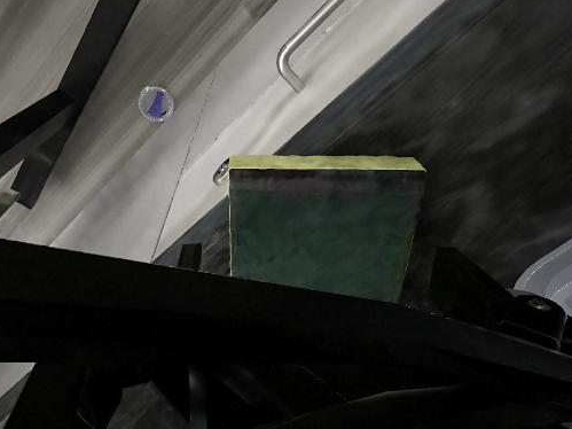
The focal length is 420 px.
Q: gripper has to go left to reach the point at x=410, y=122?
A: No
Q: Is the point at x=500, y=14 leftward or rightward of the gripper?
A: Right, that's it.
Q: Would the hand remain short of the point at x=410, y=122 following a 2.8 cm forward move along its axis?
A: No
